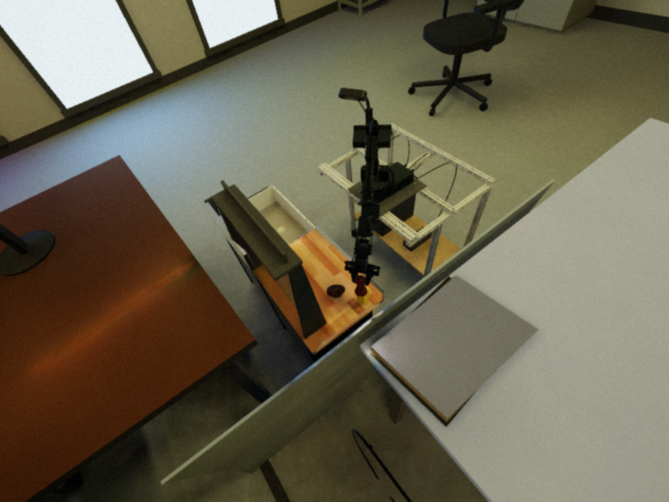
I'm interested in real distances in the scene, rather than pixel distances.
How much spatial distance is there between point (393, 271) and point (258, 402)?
918mm

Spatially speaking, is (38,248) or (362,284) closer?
(362,284)

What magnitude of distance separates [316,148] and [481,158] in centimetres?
114.5

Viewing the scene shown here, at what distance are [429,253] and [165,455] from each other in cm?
137.5

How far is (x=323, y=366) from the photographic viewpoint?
0.830 metres

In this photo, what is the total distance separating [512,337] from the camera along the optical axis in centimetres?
76.4

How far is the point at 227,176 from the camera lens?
7.761 feet

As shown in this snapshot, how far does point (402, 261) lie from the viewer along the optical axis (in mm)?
1771

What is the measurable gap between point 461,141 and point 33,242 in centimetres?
242.5

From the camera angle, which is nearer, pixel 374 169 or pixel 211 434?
pixel 374 169

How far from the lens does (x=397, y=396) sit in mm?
999

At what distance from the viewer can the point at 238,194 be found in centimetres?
87.2

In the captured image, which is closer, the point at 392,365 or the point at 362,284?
the point at 392,365

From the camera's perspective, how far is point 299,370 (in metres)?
1.471

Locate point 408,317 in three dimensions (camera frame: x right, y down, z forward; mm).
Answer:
(180, 163, 815)

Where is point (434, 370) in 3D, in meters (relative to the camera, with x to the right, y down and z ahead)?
(0.219, 0.265, 0.735)

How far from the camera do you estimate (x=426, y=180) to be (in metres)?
2.126
